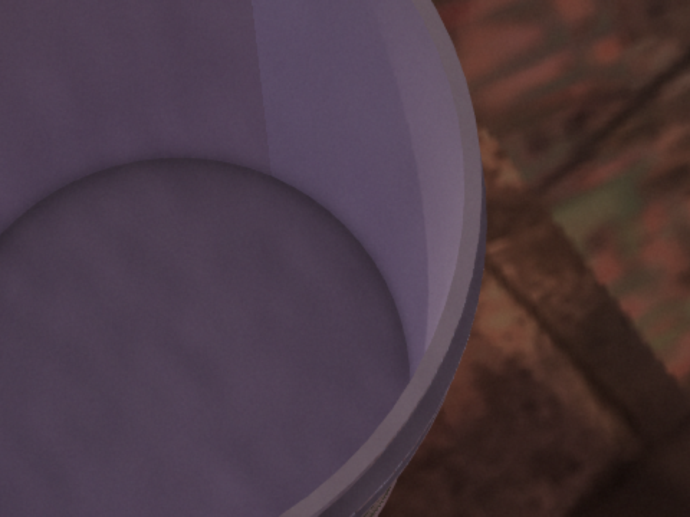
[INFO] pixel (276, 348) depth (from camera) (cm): 108.2
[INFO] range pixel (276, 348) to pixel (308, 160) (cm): 9.8
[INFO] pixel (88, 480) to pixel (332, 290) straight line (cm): 15.3
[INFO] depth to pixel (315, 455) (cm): 106.8
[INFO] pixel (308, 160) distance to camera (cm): 105.1
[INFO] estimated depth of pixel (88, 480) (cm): 106.8
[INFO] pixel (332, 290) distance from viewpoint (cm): 108.9
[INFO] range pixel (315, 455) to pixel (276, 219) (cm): 12.3
